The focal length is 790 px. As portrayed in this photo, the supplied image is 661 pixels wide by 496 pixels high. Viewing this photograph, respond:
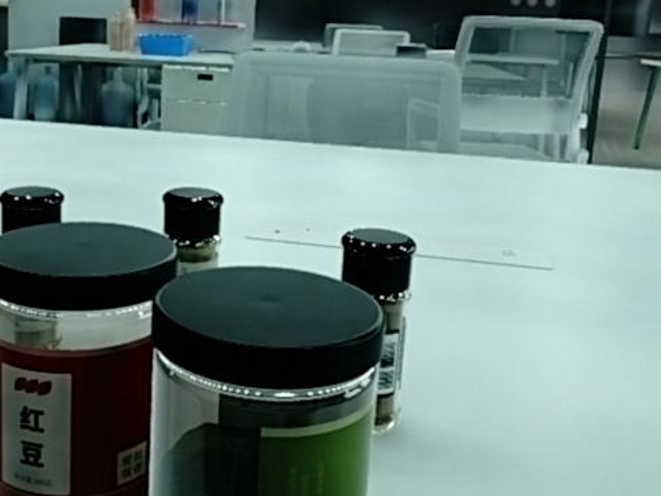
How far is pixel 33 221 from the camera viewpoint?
46.0 cm

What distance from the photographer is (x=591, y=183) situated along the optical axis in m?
1.23

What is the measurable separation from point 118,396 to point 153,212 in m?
0.57

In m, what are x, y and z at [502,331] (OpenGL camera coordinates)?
(0.124, -0.060, -0.623)

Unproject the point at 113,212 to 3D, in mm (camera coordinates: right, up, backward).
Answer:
(-243, 39, -856)

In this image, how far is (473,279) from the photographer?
738mm

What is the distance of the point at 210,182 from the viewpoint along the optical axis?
1.04 meters

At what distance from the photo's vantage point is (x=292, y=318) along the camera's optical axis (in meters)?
0.28

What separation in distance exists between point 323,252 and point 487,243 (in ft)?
0.61

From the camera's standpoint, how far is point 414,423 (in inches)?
18.64

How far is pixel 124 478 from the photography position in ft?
1.10

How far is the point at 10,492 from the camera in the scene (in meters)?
0.33

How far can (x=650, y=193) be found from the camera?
1.20 m

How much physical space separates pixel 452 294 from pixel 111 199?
16.90 inches

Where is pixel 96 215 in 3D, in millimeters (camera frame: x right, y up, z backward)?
(-257, 36, -839)
